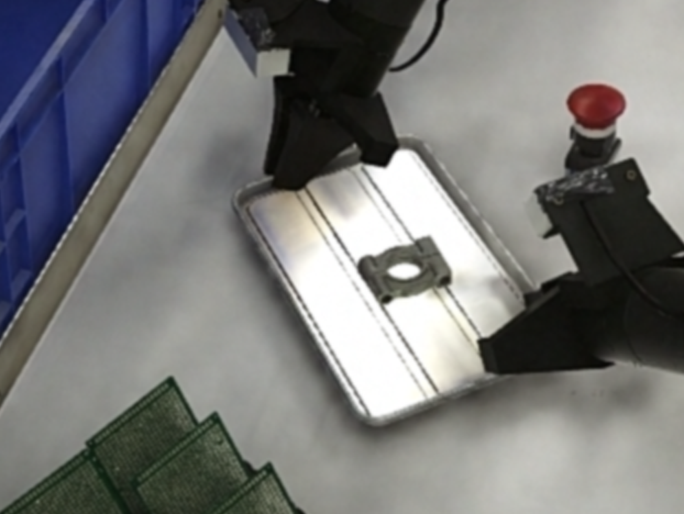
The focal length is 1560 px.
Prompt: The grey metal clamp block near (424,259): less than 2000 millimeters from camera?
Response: Yes.

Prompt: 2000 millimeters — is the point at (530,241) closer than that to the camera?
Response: Yes.

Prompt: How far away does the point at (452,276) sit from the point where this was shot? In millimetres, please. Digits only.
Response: 1004

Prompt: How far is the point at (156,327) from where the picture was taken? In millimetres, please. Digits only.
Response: 1023

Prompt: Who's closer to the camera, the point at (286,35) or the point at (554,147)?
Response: point at (286,35)

